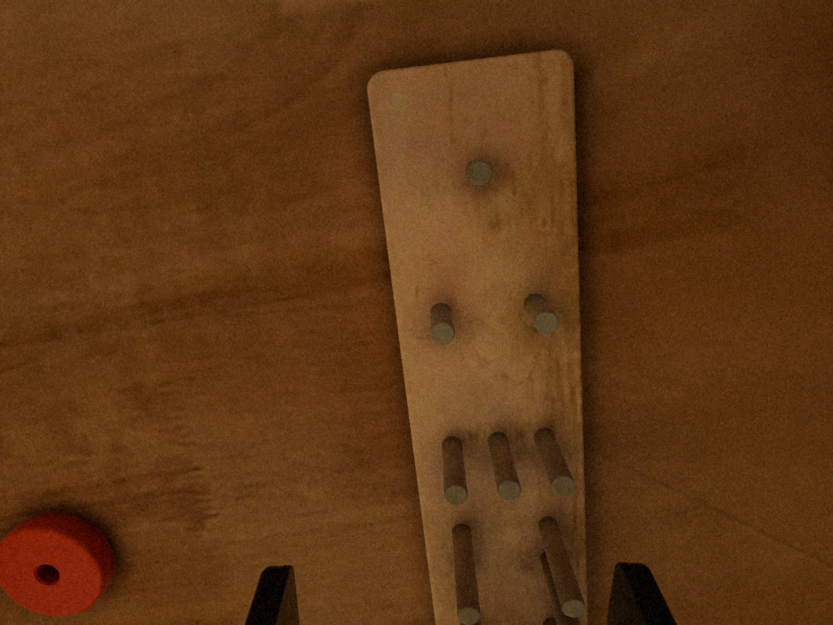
1. What left-right and up-down translation of the end effector aligns it with the wooden peg board @ (473, 215), leaving depth alone, in m? Reply in plain English.
0.007 metres to the right and 0.074 metres up in the gripper's frame.
2. The distance from the gripper fingertips to the point at (0, 449) is what, in m? Tell me briefly.
approx 0.158 metres
3. Give me the side offset to the point at (135, 448), measured from the fingertips. Measure in m. Tell me briefly.
Best guess: 0.102 metres to the left.
4. In the end effector frame, what up/down move lines me up with the point at (329, 296), in m? Tell me briefly.
I'd say 0.047 metres up.
5. Along the tool's pointing axis, how far past the tip is the wooden peg board @ (473, 215), in m? Tell me briefly.
Around 0.048 metres to go.
6. Along the approach direction, how far must the gripper still advance to reach the point at (135, 448), in m? Tell me briefly.
About 0.056 metres along the axis.
7. Along the approach direction, how far must the gripper still advance to reach the point at (329, 296), in m? Tell me briefly.
About 0.058 metres along the axis.
